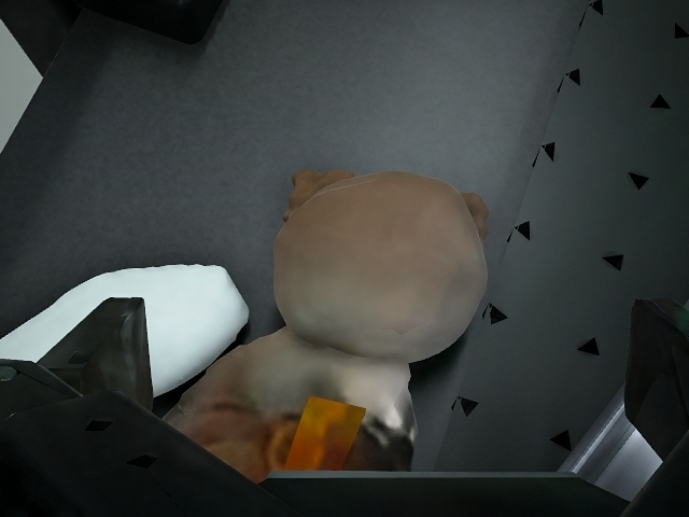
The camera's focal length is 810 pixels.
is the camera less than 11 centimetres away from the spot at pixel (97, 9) No.
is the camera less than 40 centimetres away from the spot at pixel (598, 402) Yes.
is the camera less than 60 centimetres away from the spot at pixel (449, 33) Yes.
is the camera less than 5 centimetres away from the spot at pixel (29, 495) No.
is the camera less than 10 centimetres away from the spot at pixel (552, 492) Yes.
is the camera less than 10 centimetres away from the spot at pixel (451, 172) No.
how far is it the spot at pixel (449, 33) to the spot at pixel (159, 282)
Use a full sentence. From the spot at pixel (449, 33) to the spot at pixel (159, 282) it is 11.9 centimetres.
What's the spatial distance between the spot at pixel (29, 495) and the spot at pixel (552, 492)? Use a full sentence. A string stretched from the spot at pixel (29, 495) to the spot at pixel (552, 492) would measure 4.7 centimetres.
